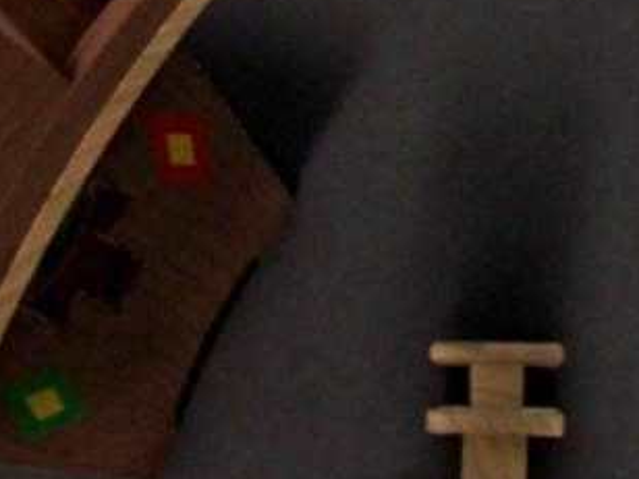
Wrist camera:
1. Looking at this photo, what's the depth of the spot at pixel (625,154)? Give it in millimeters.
Roughly 180mm.
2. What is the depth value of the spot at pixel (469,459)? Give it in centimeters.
Roughly 13.4cm.
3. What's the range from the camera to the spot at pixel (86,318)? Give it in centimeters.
Roughly 14.0cm.
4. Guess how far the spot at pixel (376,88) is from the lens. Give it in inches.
Roughly 8.4in.
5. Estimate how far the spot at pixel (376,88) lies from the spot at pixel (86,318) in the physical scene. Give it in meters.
Roughly 0.122m.
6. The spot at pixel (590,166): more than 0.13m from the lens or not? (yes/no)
Yes.
